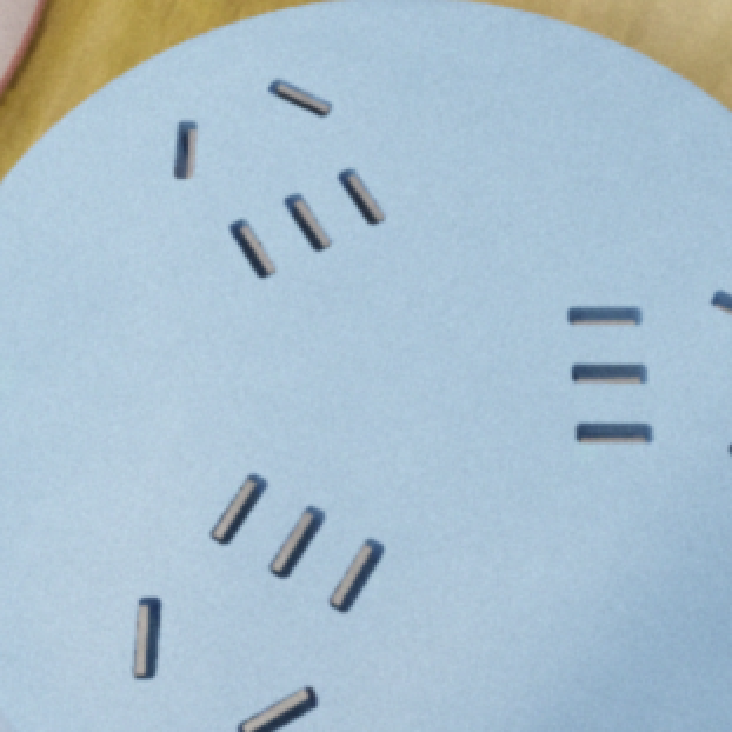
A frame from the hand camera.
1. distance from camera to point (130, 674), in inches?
Point (130, 674) has a depth from the camera of 4.8 inches.
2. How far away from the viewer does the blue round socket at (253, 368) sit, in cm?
Seen from the camera, the blue round socket at (253, 368) lies at a depth of 13.4 centimeters.
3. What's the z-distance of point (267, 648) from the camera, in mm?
Point (267, 648) is at a depth of 122 millimeters.
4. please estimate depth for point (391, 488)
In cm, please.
From the lens, point (391, 488) is about 12.9 centimeters away.
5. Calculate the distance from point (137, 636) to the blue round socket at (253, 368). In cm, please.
The actual distance between point (137, 636) and the blue round socket at (253, 368) is close to 2.8 centimeters.
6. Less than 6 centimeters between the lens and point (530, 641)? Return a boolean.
False
